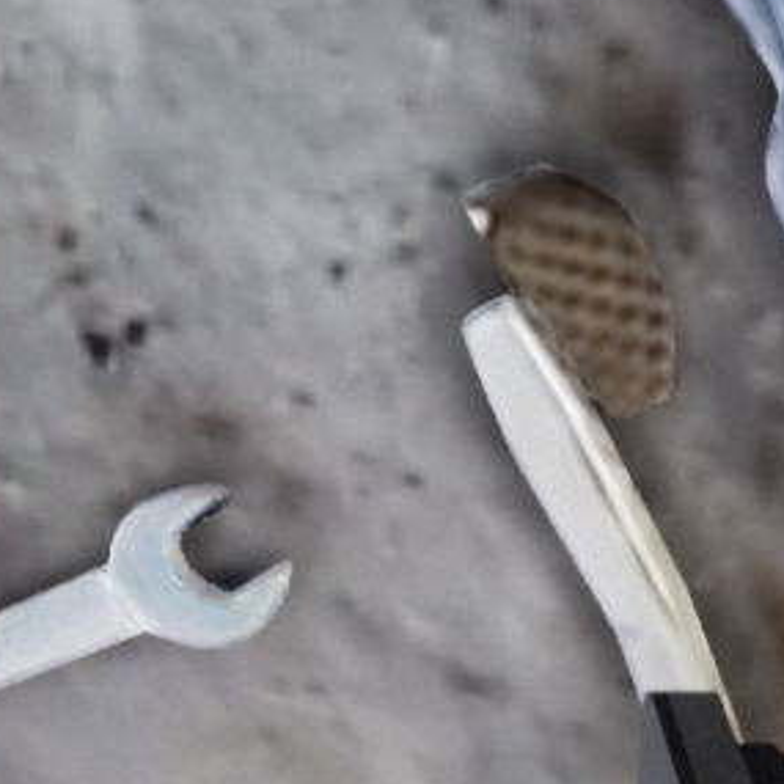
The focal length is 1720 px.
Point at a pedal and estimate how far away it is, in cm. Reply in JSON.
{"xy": [590, 292], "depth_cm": 23.0}
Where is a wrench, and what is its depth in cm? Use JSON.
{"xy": [149, 590], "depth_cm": 26.3}
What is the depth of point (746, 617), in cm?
24.8
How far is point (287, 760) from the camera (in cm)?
27.6
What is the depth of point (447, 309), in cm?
24.1
